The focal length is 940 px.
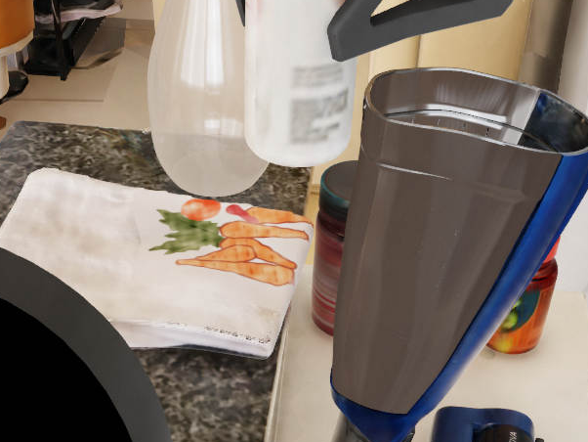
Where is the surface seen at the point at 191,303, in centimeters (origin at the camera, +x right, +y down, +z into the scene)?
(-6.2, 5.0, 56.8)

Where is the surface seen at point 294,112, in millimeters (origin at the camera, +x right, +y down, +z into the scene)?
(0, -36, 315)

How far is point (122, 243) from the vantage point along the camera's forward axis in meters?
0.626

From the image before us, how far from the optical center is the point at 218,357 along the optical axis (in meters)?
0.564

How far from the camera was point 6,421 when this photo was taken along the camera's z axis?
0.020m

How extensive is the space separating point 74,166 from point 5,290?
0.733 meters

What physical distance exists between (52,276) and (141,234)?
2.053 ft

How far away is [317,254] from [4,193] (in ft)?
0.830

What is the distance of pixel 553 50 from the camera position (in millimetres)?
1776

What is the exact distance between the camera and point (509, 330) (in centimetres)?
77.4

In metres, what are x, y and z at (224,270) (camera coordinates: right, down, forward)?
(-0.045, 0.031, 0.598)

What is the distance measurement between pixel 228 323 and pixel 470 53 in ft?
3.287

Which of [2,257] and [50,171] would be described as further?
[50,171]

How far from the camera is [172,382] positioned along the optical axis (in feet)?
1.790

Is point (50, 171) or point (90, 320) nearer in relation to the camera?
point (90, 320)

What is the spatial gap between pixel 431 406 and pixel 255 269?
5.80 inches

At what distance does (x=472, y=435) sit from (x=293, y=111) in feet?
1.400

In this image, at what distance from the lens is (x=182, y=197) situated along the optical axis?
0.674 m

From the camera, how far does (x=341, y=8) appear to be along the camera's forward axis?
11.67 inches

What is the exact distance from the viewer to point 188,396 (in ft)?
1.763
